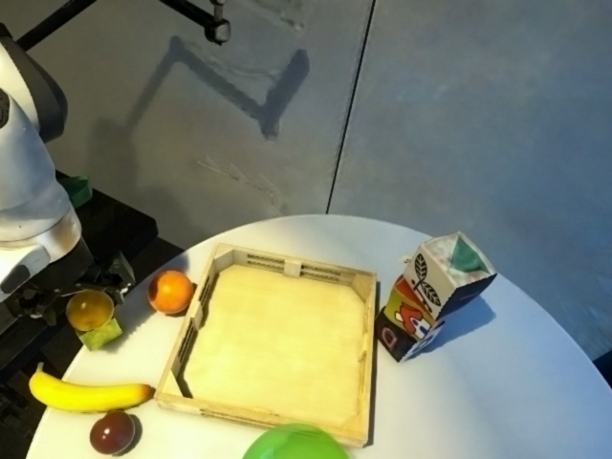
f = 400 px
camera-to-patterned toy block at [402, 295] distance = 58 cm
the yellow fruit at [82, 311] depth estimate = 56 cm
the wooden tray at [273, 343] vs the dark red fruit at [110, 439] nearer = the dark red fruit
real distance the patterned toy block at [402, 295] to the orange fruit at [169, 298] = 36 cm
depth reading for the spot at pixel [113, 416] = 53 cm
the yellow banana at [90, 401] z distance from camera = 55 cm
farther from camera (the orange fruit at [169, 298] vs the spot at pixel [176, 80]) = the spot at pixel [176, 80]
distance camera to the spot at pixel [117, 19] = 124 cm
